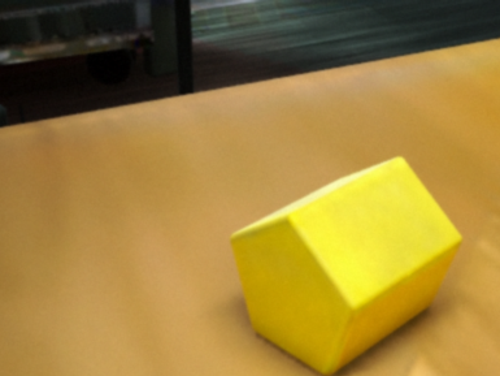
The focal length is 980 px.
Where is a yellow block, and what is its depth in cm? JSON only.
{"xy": [308, 275], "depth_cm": 21.7}
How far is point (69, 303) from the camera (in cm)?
25.0
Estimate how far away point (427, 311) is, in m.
0.252
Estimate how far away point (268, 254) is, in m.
0.225
